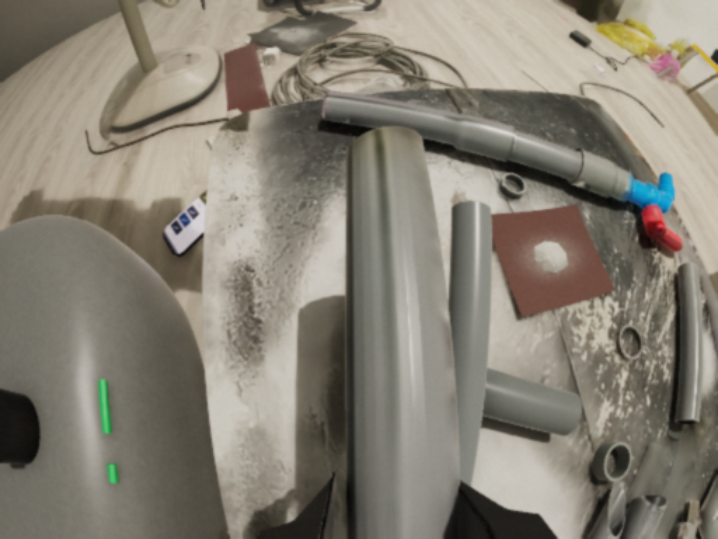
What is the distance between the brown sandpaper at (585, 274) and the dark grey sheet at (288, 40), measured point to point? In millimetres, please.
approx 990 millimeters
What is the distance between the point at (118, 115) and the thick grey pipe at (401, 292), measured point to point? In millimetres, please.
approx 936 millimeters
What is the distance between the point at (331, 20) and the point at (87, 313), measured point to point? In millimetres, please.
approx 1072 millimeters
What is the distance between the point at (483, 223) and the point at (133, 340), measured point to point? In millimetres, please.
approx 282 millimeters
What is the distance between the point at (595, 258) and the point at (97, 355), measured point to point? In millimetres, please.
approx 398 millimeters
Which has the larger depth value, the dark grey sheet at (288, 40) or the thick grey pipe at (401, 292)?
Probably the dark grey sheet.
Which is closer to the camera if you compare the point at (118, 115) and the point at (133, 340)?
I'd say the point at (133, 340).
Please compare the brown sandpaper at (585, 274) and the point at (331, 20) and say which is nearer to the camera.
The brown sandpaper at (585, 274).
